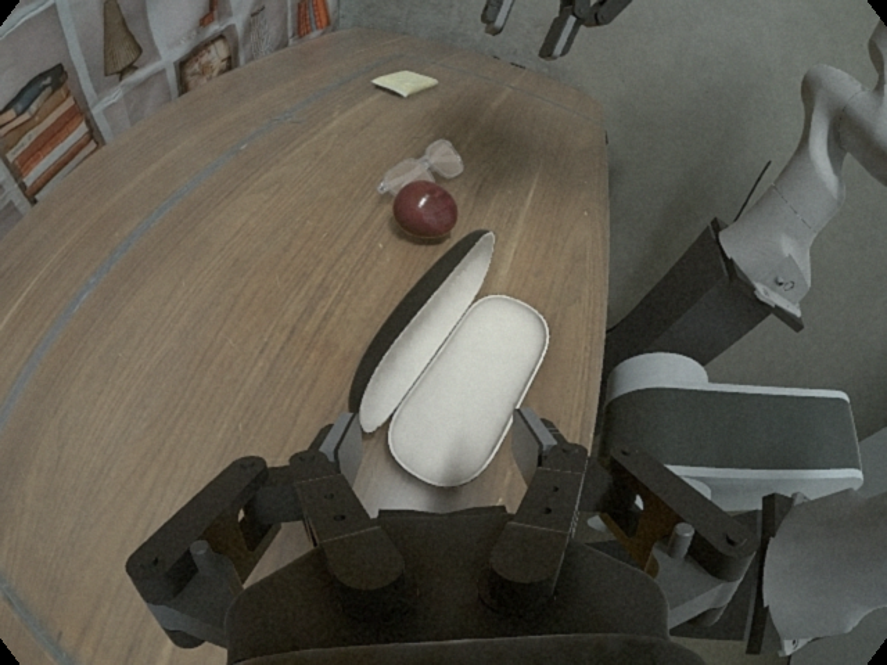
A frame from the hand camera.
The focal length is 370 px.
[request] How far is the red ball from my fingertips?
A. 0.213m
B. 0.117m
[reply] A
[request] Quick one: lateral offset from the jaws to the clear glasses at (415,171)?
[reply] Left: 0.017m.
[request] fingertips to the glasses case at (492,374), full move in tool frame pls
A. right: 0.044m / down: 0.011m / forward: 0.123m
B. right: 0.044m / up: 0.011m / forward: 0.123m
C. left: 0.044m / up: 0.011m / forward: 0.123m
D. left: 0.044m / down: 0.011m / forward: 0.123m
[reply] A
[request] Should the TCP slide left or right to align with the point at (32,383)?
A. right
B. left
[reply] B
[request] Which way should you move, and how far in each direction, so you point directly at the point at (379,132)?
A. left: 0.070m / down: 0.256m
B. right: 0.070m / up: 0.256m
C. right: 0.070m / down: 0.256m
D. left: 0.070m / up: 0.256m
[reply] D
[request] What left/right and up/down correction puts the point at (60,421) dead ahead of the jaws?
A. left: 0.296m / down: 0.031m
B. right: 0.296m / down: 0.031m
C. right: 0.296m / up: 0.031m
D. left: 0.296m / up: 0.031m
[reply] A
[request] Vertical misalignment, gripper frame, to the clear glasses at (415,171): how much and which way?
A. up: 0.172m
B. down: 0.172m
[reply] A
